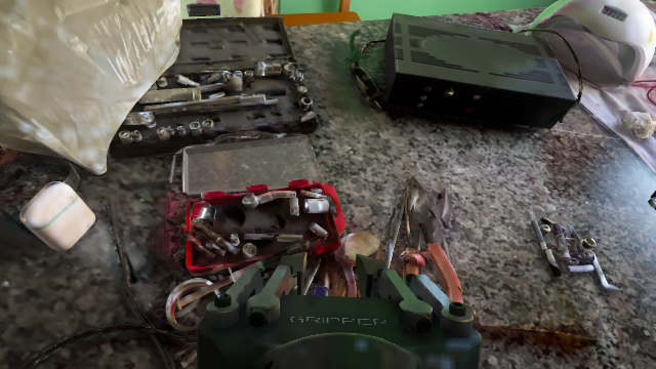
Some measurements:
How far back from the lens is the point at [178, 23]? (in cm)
46.2 cm.
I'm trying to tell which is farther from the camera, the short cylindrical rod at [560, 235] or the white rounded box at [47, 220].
The short cylindrical rod.
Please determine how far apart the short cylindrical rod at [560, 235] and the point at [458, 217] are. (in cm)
11.6 cm.
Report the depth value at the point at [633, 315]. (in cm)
39.3 cm.
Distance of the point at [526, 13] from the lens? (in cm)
76.5 cm.
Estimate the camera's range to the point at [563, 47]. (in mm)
688 mm.
